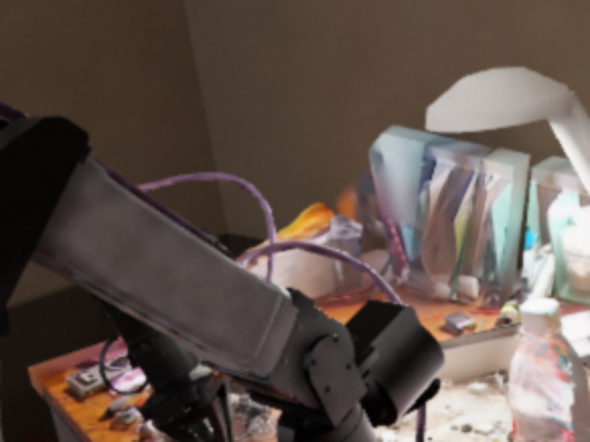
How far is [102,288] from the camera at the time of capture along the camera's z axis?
0.51 meters

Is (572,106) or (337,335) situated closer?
(337,335)

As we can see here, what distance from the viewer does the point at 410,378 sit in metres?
0.66

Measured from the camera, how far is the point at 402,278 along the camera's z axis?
1.62 metres

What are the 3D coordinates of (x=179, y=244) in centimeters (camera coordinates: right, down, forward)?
(-6.3, 1.3, 52.9)

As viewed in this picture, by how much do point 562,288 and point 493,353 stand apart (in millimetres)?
239

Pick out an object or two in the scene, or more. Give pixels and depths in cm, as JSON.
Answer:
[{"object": "desk lamp", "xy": [518, 86], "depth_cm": 91.1}, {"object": "clear water bottle", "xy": [566, 414], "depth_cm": 76.0}]

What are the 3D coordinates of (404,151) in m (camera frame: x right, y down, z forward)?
(0.169, -0.107, 1.533)

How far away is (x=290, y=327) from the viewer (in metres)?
0.58

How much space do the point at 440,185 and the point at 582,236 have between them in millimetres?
218

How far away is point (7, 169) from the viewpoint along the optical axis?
43.8cm

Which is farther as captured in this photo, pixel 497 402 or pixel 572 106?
pixel 497 402

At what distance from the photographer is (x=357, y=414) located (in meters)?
0.63

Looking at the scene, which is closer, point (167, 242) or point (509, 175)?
point (167, 242)

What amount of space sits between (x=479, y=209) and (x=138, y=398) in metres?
0.54

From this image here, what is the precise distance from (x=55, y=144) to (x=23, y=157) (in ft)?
0.06

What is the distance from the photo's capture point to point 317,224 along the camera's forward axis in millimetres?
1707

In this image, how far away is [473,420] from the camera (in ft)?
3.55
